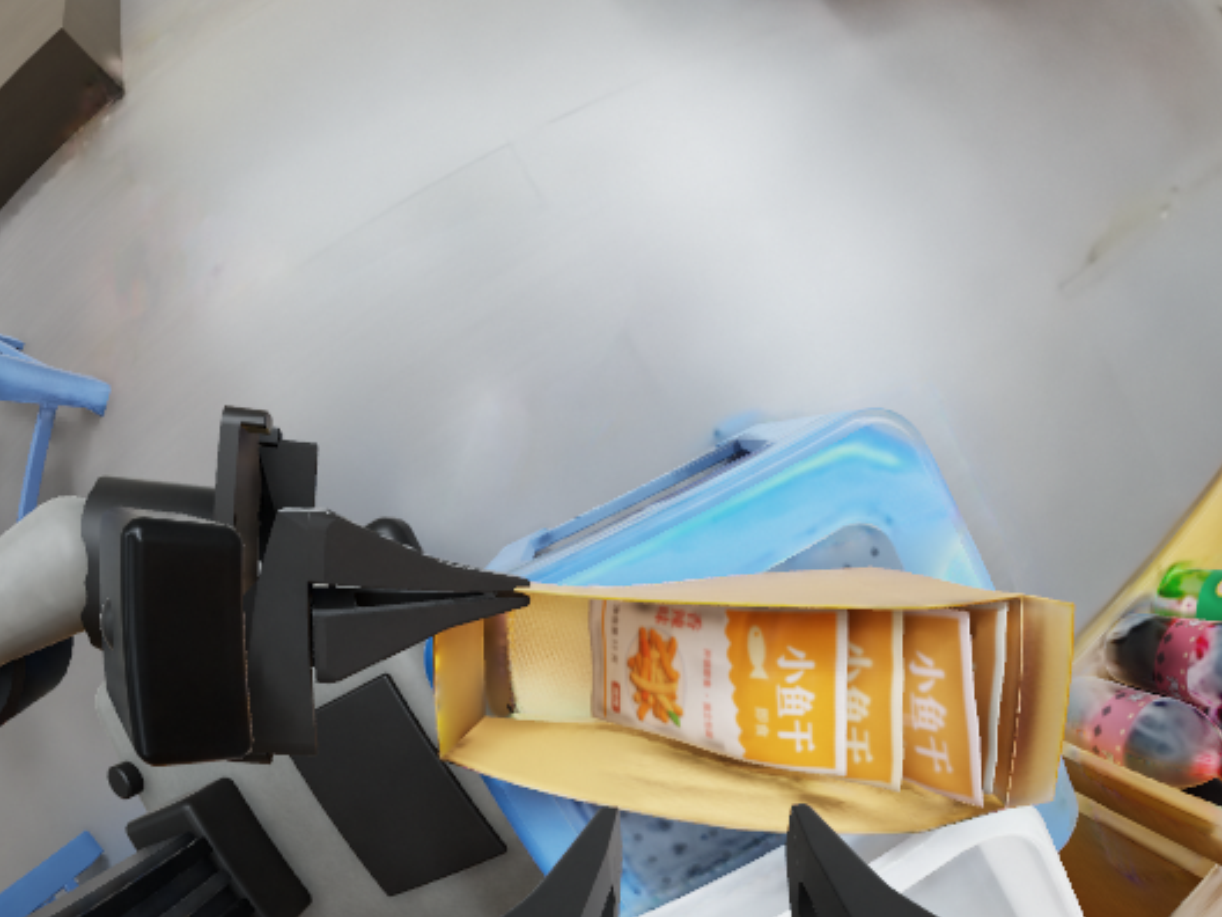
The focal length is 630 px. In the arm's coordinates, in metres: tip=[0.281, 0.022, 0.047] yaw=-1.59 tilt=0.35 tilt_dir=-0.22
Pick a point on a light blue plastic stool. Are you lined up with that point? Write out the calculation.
Light blue plastic stool: at (771, 524)
Spot straight below the gripper: (668, 669)
Offset right in the picture ≈ 0.049 m
Offset up in the picture ≈ 0.055 m
Picture right, in the arm's axes = (cos(yaw), sin(yaw)) = (cos(-1.59), sin(-1.59)) = (-0.019, -1.000)
Picture up, in the arm's axes = (-sin(yaw), cos(yaw)) = (1.000, -0.019)
Move = offset right × picture right + offset up × picture up = 0.049 × (-0.019, -1.000) + 0.055 × (1.000, -0.019) = (0.054, -0.050) m
Target = tip + move = (0.281, 0.022) + (0.054, -0.050) = (0.335, -0.028) m
Distance to move = √(0.054² + (-0.050)²) = 0.074 m
Lined up (within 0.02 m)? 0.074 ≥ 0.02, so no
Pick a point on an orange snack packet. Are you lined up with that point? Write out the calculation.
Orange snack packet: at (938, 705)
Spot straight below the gripper: (668, 669)
Offset right in the picture ≈ 0.079 m
Offset up in the picture ≈ -0.002 m
Picture right, in the arm's axes = (cos(yaw), sin(yaw)) = (cos(-1.59), sin(-1.59)) = (-0.019, -1.000)
Picture up, in the arm's axes = (-sin(yaw), cos(yaw)) = (1.000, -0.019)
Move = offset right × picture right + offset up × picture up = 0.079 × (-0.019, -1.000) + (-0.002) × (1.000, -0.019) = (-0.004, -0.079) m
Target = tip + move = (0.281, 0.022) + (-0.004, -0.079) = (0.277, -0.057) m
Distance to move = √((-0.004)² + (-0.079)²) = 0.079 m
Lined up (within 0.02 m)? 0.079 ≥ 0.02, so no
